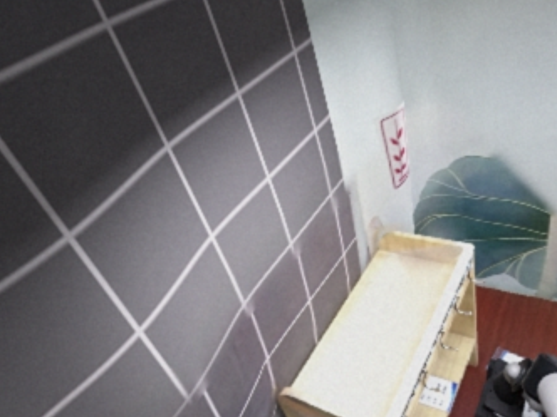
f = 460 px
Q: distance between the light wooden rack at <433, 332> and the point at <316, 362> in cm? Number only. 20.7
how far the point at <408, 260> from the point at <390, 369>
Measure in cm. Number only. 25.5
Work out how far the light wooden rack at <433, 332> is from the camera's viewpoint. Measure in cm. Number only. 66.4
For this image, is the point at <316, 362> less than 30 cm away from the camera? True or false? False.
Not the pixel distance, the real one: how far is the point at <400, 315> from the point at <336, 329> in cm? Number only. 11.6
